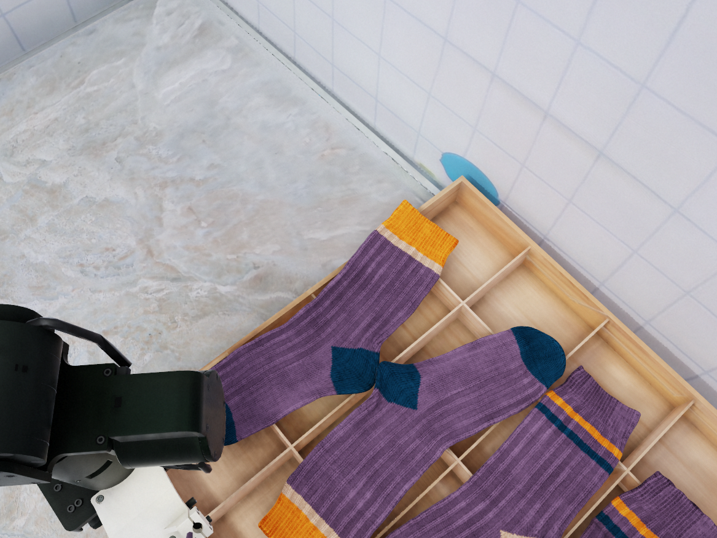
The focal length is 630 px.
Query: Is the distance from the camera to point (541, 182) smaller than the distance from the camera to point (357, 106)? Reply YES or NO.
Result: YES
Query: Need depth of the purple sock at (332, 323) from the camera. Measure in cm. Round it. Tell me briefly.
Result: 63 cm from the camera.
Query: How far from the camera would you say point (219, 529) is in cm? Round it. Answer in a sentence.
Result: The camera is 58 cm from point (219, 529).
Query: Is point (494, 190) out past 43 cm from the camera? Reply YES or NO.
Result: YES
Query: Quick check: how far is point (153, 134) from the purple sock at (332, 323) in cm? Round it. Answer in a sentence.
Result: It's about 35 cm.
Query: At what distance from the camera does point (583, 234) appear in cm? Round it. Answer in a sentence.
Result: I'd estimate 64 cm.
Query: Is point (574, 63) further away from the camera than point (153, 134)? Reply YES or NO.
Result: NO
